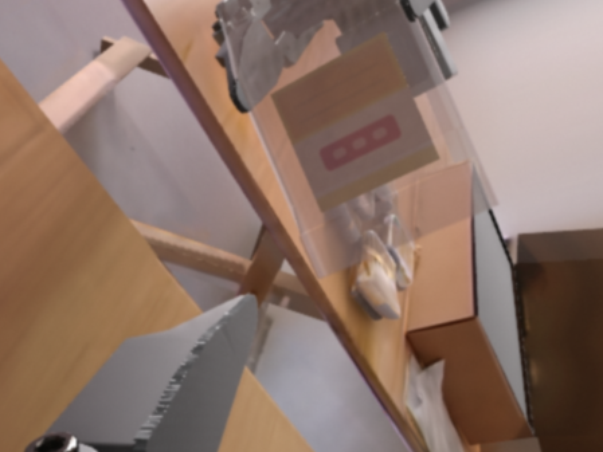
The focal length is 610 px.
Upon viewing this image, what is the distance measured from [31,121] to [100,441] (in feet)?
0.861

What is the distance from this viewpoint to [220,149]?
0.477 m

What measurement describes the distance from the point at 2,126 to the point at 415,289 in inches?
22.19

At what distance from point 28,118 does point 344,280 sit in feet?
1.170

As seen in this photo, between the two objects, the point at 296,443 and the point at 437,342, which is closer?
the point at 296,443

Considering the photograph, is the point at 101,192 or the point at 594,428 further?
the point at 594,428

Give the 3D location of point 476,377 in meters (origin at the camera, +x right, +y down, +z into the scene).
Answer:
(0.213, 0.185, 0.731)

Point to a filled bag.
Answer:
[376,290]

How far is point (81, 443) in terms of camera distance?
0.073m

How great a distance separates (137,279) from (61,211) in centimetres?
5.7

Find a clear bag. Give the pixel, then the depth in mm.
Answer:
(369,78), 180 mm

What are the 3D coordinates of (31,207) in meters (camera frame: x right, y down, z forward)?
(-0.123, -0.009, 0.287)

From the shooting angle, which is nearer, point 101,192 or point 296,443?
point 101,192

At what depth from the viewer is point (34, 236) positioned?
0.931ft

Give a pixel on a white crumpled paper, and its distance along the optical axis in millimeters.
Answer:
[422, 408], 652 millimeters

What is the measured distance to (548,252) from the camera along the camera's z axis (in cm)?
105.5

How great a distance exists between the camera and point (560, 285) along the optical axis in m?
0.981

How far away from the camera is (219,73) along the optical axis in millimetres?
483

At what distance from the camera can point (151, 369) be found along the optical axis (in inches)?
3.46

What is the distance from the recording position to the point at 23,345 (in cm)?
26.4
